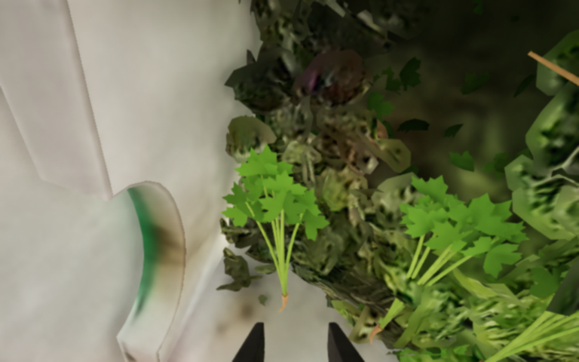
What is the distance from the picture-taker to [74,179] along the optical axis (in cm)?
8.4

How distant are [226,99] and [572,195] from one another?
0.506 feet

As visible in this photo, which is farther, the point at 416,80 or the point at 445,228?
the point at 416,80

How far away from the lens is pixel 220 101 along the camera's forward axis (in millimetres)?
146

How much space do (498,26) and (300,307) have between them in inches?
8.46

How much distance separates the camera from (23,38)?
62 millimetres

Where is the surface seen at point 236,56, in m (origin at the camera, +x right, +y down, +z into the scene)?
(-0.027, -0.064, 0.150)

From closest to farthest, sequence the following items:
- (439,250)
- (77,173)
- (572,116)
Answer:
(77,173)
(572,116)
(439,250)

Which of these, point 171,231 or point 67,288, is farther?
point 171,231

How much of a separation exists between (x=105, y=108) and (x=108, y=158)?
0.01 meters

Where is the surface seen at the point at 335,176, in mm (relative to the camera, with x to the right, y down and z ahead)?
(26, -3, 164)

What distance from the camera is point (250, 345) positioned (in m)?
0.10

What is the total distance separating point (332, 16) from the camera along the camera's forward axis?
14.3 centimetres

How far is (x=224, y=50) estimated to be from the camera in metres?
0.13

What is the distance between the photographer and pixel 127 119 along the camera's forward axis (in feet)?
0.27

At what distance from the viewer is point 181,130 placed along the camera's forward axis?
0.12 metres

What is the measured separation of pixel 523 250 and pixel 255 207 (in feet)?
0.45
